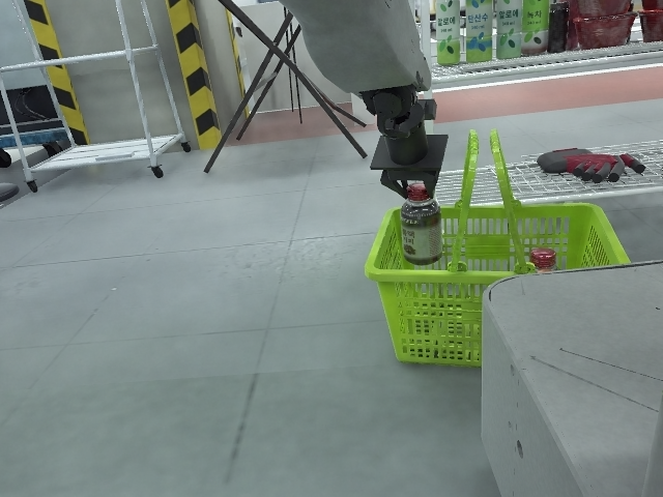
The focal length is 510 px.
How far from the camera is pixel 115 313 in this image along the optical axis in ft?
3.503

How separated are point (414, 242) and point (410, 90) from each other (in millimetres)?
278

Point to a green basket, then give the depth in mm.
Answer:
(592,238), 804 mm

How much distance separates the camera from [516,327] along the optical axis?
45.6 centimetres

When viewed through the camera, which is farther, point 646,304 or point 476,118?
point 476,118

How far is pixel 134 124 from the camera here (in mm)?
2363

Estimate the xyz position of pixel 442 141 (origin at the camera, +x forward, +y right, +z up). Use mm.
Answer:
(722, 159, 153)

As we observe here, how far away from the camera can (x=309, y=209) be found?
4.886 feet

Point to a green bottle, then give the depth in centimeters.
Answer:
(444,46), 112.3 centimeters

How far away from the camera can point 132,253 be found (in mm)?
1353

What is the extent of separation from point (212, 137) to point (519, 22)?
1604mm

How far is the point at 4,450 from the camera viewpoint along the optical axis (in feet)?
2.420

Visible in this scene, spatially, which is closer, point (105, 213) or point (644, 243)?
point (644, 243)

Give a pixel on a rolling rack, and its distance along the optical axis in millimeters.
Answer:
[76, 157], 2127 millimeters

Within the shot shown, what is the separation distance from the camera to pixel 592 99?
7.696 feet

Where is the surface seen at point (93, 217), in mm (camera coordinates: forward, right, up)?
(1662, -781, 100)

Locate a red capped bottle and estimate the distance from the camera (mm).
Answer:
[427,222], 792 mm

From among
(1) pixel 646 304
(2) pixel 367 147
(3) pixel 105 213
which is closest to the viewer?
(1) pixel 646 304

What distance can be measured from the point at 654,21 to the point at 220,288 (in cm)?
105.5

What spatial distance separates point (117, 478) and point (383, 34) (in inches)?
24.97

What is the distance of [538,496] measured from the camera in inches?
15.42
